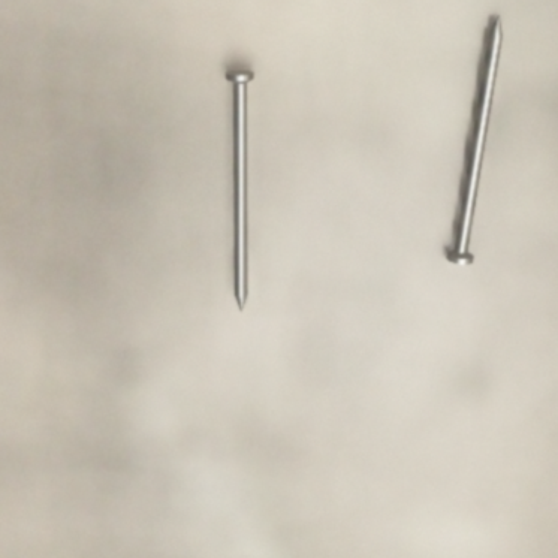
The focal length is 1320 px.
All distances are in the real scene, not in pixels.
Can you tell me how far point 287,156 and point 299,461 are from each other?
0.044 metres

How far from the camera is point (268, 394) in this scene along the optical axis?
0.181 metres

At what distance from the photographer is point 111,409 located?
18.2 cm

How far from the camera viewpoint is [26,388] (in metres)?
0.181

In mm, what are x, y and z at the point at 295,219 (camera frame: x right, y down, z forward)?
(2, -8, 173)

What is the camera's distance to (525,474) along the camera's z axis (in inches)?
7.31

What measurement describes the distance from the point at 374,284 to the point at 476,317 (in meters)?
0.015

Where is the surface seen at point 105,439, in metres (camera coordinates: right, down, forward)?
(-0.024, 0.022, 0.184)

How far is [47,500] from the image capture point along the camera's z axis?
0.614ft

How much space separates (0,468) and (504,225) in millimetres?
78

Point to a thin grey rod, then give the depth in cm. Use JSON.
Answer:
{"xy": [241, 84], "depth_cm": 16.4}

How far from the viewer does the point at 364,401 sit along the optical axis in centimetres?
18.2

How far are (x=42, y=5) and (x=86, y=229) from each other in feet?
0.097

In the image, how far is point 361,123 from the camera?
0.552 feet

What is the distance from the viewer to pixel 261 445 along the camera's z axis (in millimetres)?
184
